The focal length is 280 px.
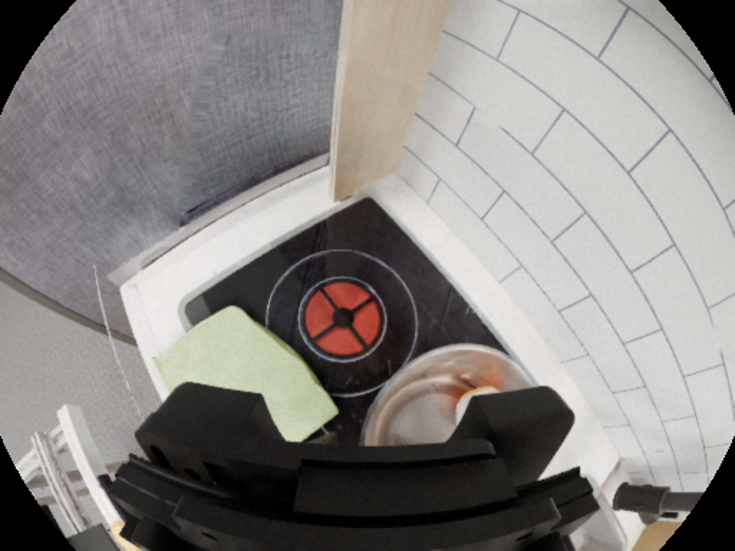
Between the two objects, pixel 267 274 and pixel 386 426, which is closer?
pixel 386 426

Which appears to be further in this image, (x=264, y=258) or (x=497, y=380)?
(x=264, y=258)

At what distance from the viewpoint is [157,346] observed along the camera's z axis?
163mm

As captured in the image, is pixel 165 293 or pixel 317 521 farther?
pixel 165 293

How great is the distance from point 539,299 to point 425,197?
137 mm

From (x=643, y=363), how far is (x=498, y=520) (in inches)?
8.72

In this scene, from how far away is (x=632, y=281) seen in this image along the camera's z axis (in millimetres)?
118

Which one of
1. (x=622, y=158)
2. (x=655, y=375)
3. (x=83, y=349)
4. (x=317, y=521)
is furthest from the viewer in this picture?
(x=83, y=349)

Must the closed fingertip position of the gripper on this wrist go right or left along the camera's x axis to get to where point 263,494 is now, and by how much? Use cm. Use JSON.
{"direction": "left", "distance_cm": 1.6}

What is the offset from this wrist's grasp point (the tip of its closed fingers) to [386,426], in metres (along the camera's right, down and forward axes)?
(0.014, 0.008, 0.026)

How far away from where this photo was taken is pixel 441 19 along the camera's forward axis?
0.388ft

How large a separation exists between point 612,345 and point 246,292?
282 millimetres

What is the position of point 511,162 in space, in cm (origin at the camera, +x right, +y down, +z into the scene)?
(9.6, -7.5, 15.6)

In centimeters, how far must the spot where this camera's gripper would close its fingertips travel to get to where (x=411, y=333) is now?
8.3

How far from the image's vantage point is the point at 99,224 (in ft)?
0.594

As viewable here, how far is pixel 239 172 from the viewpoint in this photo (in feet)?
0.923

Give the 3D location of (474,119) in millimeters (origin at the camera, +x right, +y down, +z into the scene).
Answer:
(73, -107, 159)

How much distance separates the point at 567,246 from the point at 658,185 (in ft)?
0.258

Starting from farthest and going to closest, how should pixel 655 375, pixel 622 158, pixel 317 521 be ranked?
pixel 655 375 > pixel 622 158 > pixel 317 521

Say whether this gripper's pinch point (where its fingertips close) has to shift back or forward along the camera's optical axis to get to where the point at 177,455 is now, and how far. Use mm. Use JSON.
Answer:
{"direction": "back", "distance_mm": 107}

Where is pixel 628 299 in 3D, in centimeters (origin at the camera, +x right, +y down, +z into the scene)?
(17.3, 1.6, 12.5)

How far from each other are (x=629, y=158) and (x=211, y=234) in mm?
296

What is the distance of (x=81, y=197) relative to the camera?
0.145 m

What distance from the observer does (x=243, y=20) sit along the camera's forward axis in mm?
138

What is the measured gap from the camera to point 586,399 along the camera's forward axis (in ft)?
0.626

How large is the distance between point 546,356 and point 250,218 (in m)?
0.288

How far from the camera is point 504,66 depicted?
0.383 feet
